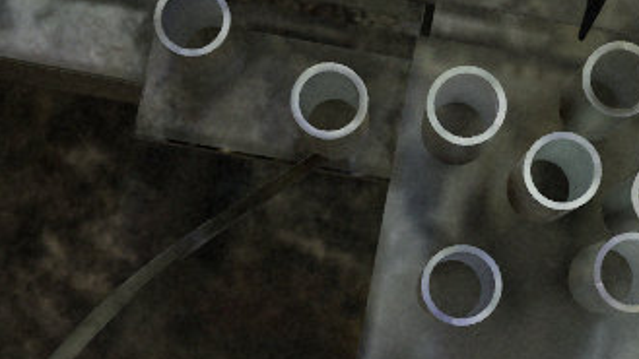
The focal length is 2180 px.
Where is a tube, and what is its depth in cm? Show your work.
Pixel: (605, 61)
Endpoints: (581, 66), (633, 117)
Size in pixels = sqrt((633 - 581)^2 + (117 - 66)^2) = 73 px
Real size ≈ 4.2 cm
Distance from the camera = focal length * real size / size in pixels = 2180 * 4.2 / 73 = 125.4 cm
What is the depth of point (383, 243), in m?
1.397
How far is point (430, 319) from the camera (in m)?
1.395
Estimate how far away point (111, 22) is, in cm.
147.8
